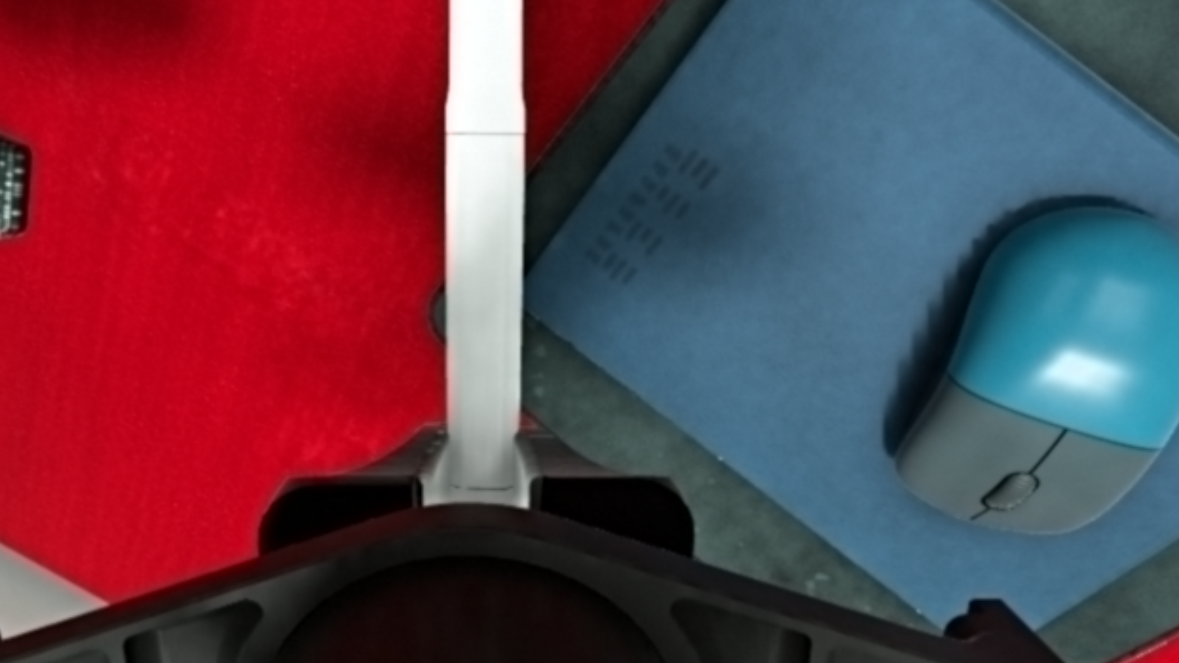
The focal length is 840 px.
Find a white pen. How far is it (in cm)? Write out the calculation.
Pixel: (481, 390)
Edges: (485, 133), (485, 490)
Span in the image = 490 - 133 = 357 px
Real span ≈ 7.7 cm
Depth = focal length * real span / span in the image = 840 * 7.7 / 357 = 18.1 cm
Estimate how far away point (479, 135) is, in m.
0.167
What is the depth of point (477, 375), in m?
0.181
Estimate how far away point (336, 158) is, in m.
0.322
